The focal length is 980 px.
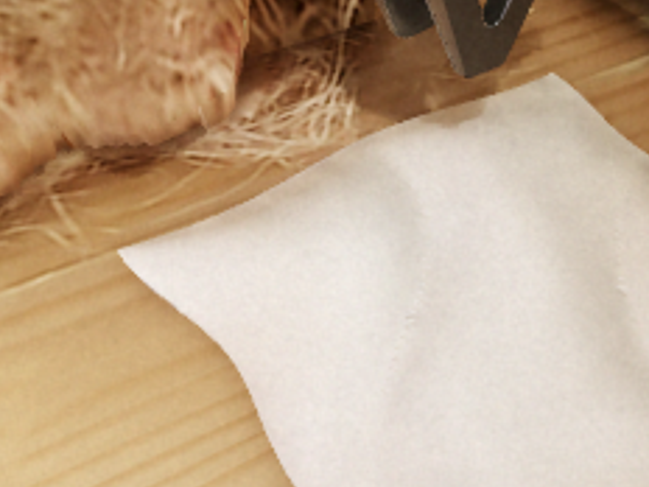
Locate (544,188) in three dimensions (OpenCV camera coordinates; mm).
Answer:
(59, -15, 258)

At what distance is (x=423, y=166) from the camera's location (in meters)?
0.270

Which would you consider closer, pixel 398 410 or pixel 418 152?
pixel 398 410

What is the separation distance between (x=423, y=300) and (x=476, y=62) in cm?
6.3

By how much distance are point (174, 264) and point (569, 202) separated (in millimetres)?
102

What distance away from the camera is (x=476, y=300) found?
0.754 ft

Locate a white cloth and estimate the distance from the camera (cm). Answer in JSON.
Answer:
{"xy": [471, 278], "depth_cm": 23.6}

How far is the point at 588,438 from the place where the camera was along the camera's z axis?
0.657ft

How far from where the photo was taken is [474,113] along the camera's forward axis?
0.287 m

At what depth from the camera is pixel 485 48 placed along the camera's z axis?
0.805 feet

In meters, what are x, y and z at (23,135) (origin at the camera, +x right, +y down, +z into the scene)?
(-0.076, -0.028, 0.265)

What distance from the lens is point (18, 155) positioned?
0.874ft

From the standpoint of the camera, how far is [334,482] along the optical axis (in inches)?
7.84

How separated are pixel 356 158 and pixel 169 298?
68mm

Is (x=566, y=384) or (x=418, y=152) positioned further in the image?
(x=418, y=152)

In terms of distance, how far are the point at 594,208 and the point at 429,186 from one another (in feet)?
0.146

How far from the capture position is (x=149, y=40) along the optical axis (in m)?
0.266
